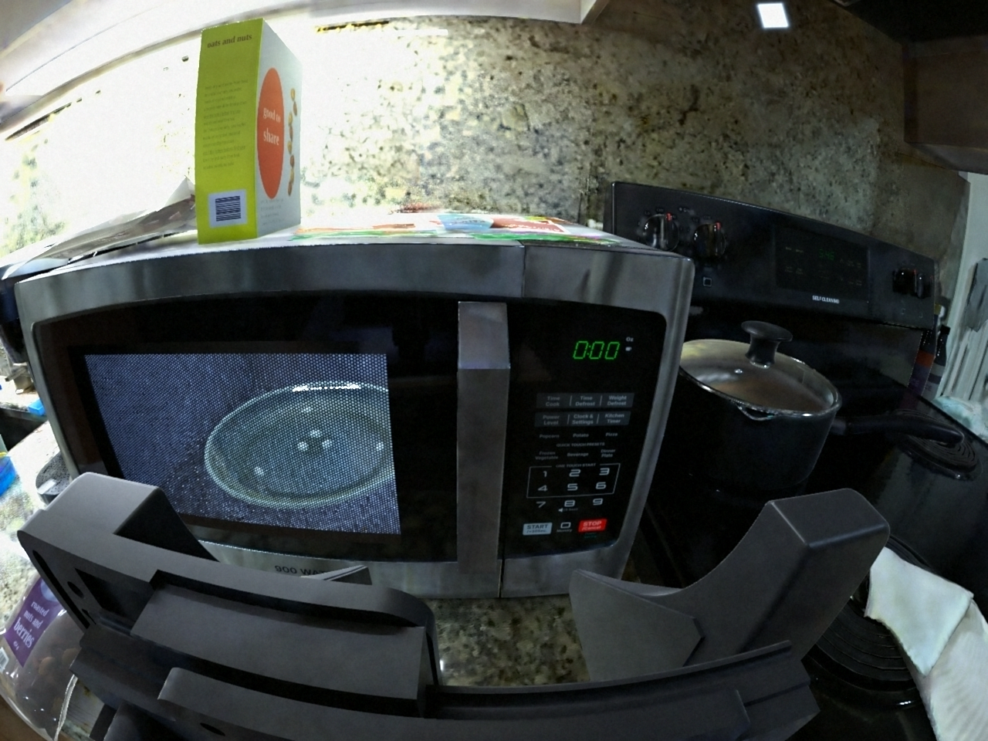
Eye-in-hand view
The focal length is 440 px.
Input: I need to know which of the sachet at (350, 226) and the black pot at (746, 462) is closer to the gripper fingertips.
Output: sachet
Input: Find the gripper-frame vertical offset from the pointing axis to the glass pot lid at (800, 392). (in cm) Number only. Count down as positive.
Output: 3.1
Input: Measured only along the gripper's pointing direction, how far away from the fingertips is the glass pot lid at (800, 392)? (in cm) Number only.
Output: 20.6
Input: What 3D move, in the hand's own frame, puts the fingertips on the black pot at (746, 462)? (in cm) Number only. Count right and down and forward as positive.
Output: (24.9, 9.2, 18.5)
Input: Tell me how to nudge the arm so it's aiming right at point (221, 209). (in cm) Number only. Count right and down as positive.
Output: (-17.2, -13.3)
